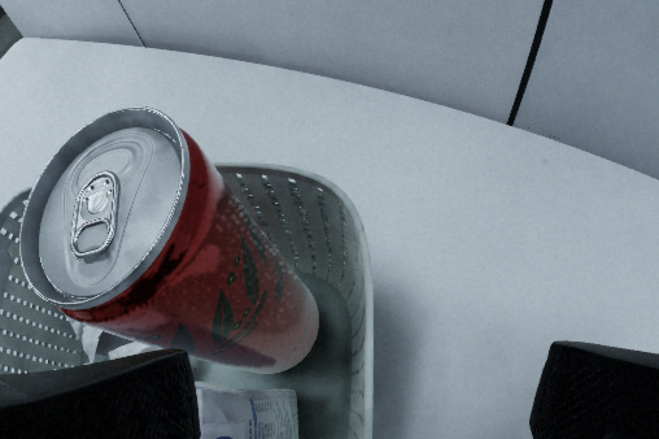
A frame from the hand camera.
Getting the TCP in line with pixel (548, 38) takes 10.8 cm right and 13.3 cm up.
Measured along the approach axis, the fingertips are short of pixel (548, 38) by 11.1 cm.
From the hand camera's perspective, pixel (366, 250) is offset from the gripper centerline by 2.5 cm up.
